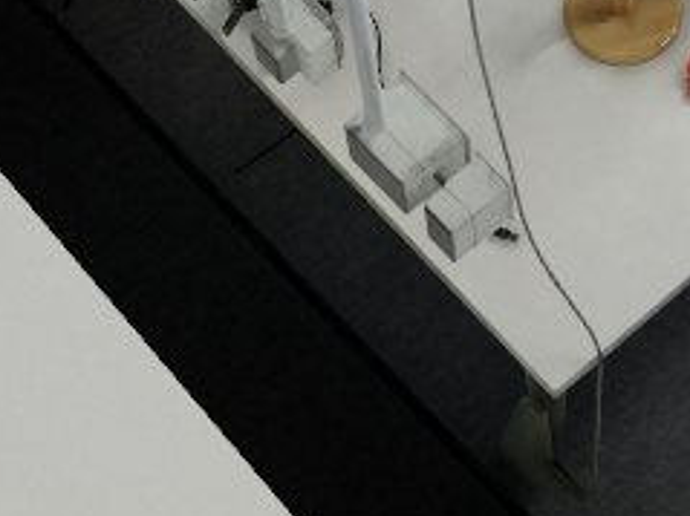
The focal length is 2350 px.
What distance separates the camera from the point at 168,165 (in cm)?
403.7

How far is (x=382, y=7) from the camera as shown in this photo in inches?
129.40

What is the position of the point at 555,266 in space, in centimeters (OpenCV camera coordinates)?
(27.9, 1.1, 312.2)

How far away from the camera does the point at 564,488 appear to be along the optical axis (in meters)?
3.53

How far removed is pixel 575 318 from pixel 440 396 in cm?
77.8

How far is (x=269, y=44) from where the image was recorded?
9.455 feet

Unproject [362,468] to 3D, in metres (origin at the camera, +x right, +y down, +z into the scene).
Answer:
(0.028, 0.338, 3.811)

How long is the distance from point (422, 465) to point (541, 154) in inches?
31.22

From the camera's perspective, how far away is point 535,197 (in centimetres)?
316.1

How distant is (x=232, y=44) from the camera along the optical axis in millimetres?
3286

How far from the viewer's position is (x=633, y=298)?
10.159 feet

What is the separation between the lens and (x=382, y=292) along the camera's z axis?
154.25 inches

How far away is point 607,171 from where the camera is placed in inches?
124.63

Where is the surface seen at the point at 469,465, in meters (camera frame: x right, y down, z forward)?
(0.197, 0.329, 3.750)
